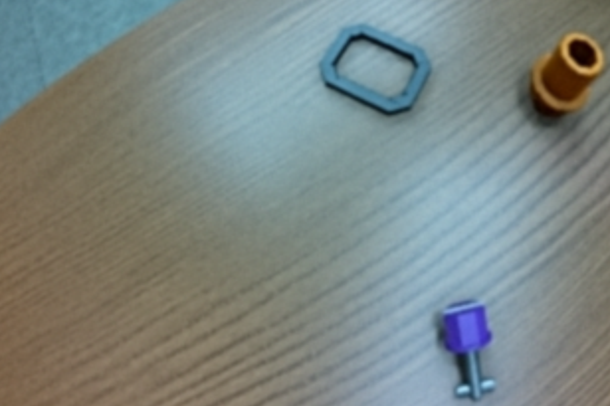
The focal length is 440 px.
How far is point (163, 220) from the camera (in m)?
0.230
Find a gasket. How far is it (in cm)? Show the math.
Position in the image: (416, 78)
Opposite edges: (331, 47), (421, 90)
Apparent size = √((421 - 331)² + (90 - 47)²) = 100 px
Physical size ≈ 5.8 cm
Depth = focal length · physical size / apparent size = 440 · 5.8 / 100 = 25.5 cm
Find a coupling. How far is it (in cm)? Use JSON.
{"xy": [557, 78], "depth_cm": 19.8}
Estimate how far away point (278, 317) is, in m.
0.207
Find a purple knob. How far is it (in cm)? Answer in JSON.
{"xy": [460, 323], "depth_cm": 17.6}
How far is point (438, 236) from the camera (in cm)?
21.4
